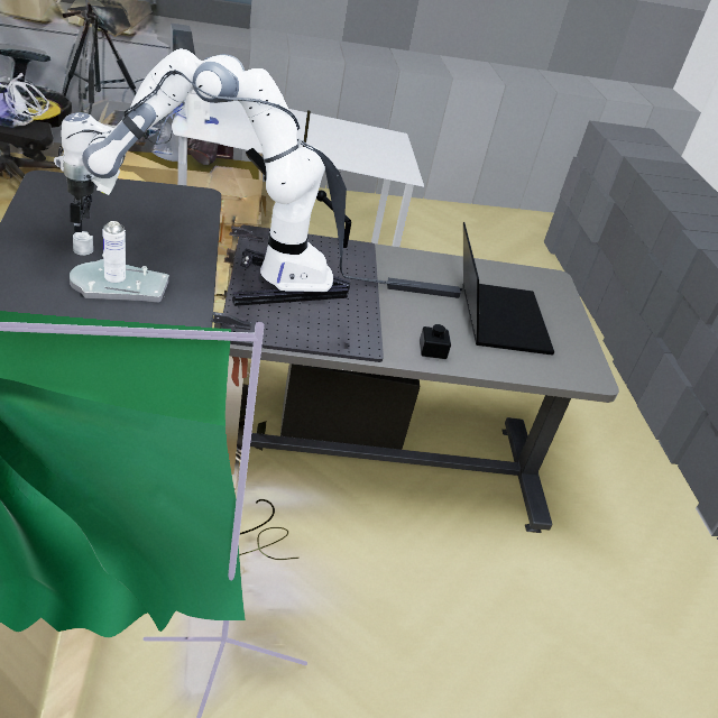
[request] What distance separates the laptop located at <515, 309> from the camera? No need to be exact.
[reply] Depth: 2.5 meters.
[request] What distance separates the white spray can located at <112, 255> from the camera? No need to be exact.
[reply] Depth: 2.2 meters.
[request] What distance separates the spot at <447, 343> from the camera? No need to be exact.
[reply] Depth: 2.3 meters.
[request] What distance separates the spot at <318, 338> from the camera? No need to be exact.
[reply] Depth: 2.2 meters.
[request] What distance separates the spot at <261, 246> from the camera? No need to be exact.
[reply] Depth: 2.6 meters.
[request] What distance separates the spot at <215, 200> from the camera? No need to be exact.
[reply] Depth: 2.8 meters.
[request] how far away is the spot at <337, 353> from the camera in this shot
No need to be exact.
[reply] The depth is 2.2 meters.
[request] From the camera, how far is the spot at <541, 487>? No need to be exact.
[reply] Its depth is about 2.9 meters.
